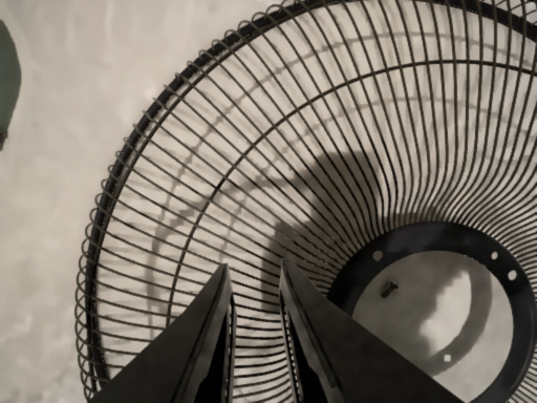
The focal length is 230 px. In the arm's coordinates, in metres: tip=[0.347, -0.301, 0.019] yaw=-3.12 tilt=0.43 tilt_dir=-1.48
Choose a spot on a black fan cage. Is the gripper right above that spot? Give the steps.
Black fan cage: pixel (345, 282)
Where the gripper would land: (256, 230)
Gap right in the picture ≈ 0.057 m
Gap up in the picture ≈ -0.029 m
Picture right, in the arm's axes = (cos(yaw), sin(yaw)) = (cos(-3.12), sin(-3.12)) = (-1.000, -0.022)
Picture up, in the arm's axes = (-sin(yaw), cos(yaw)) = (0.022, -1.000)
Move = gap right × picture right + gap up × picture up = 0.057 × (-1.000, -0.022) + (-0.029) × (0.022, -1.000) = (-0.058, 0.028) m
New position = tip + move = (0.347, -0.301) + (-0.058, 0.028) = (0.289, -0.273) m
Length of the move = √((-0.058)² + 0.028²) = 0.064 m
Lined up (within 0.02 m)? 0.064 ≥ 0.02, so no
